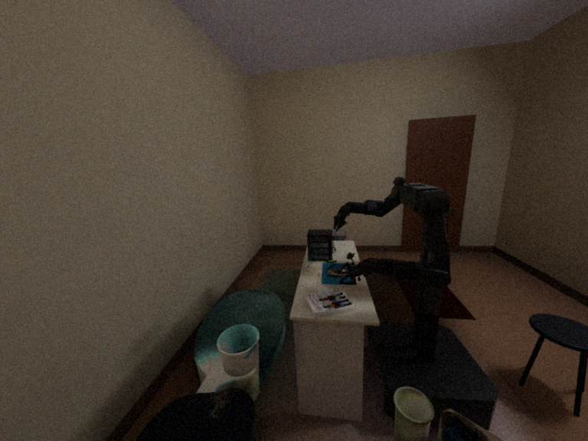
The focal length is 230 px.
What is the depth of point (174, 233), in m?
1.86
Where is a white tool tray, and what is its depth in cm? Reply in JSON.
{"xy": [315, 305], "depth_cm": 128.5}
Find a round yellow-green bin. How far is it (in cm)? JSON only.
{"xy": [405, 399], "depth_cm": 121.9}
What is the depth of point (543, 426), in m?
1.32
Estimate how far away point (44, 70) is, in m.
1.03
